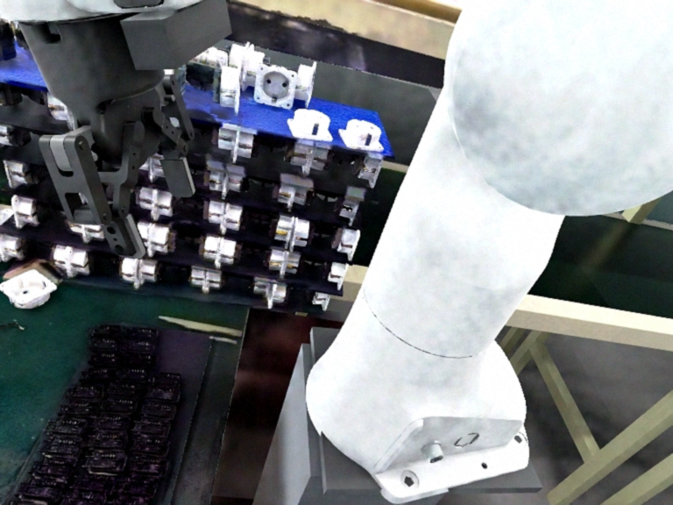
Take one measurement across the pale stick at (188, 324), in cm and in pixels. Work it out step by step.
True size ≈ 10.8 cm
Opposite edges: (158, 319), (241, 334)
Apparent size = √((241 - 158)² + (334 - 319)²) = 84 px
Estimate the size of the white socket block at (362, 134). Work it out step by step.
True size ≈ 5.2 cm
Opposite edges: (338, 132), (379, 136)
Apparent size = √((379 - 338)² + (136 - 132)²) = 41 px
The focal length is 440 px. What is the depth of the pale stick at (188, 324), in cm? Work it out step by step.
Distance = focal length · true size / apparent size = 440 · 10.8 / 84 = 56.6 cm
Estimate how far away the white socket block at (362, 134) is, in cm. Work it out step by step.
Distance = focal length · true size / apparent size = 440 · 5.2 / 41 = 55.8 cm
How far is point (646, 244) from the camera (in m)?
1.144
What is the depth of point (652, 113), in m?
0.129
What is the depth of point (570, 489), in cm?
127.4
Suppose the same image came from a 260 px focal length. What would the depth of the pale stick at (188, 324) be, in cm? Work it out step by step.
Distance = focal length · true size / apparent size = 260 · 10.8 / 84 = 33.4 cm
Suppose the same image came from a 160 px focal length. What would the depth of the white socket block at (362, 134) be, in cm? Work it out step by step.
Distance = focal length · true size / apparent size = 160 · 5.2 / 41 = 20.3 cm
